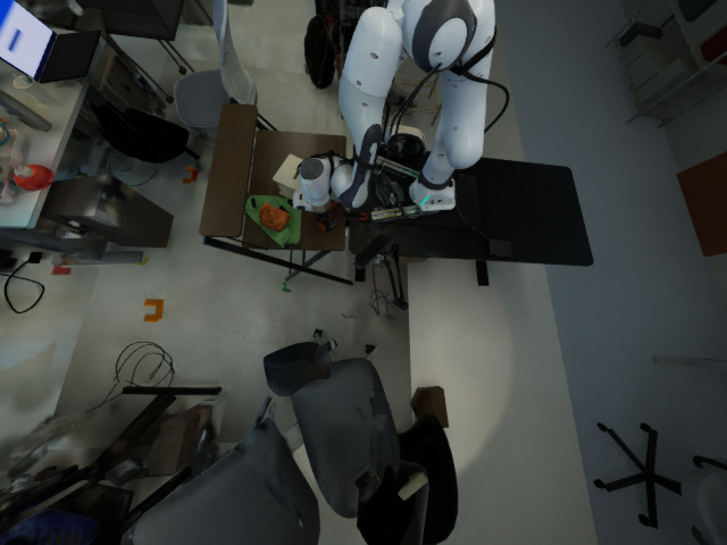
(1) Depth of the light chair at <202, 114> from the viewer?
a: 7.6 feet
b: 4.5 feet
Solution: b
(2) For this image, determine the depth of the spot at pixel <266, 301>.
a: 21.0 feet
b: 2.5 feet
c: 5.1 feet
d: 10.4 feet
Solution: c
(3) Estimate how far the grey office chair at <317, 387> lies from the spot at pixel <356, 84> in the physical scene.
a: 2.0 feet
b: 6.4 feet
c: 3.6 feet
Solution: c
